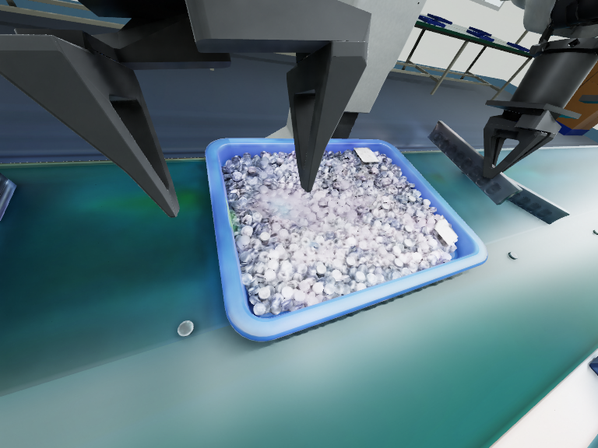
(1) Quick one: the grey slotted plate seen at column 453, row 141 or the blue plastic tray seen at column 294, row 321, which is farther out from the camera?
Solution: The grey slotted plate.
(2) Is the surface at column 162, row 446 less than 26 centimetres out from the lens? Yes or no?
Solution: Yes.
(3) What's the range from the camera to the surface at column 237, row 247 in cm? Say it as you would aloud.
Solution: Twenty-two centimetres.
